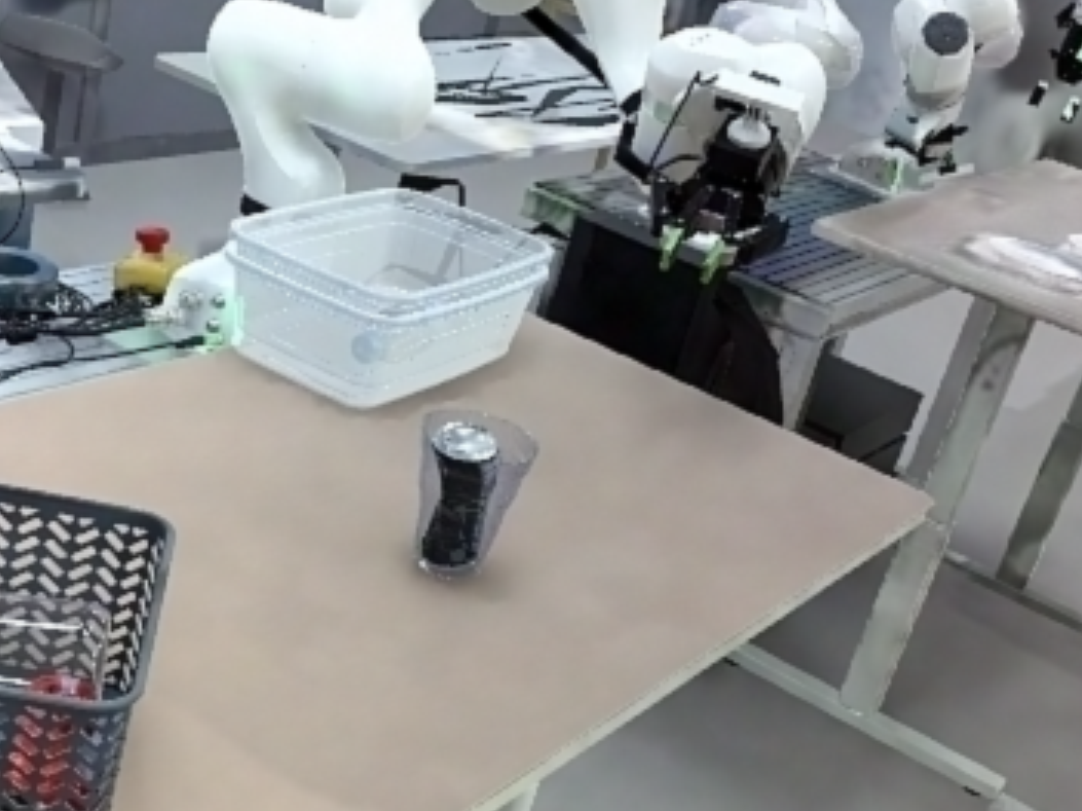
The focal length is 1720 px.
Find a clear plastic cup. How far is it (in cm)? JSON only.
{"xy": [473, 488], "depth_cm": 131.5}
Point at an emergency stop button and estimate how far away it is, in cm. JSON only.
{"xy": [143, 272], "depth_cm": 204.0}
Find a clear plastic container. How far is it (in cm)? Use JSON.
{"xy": [294, 337], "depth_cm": 161.9}
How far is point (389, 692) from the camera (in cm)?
120.3
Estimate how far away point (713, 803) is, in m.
2.760
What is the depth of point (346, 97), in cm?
180.4
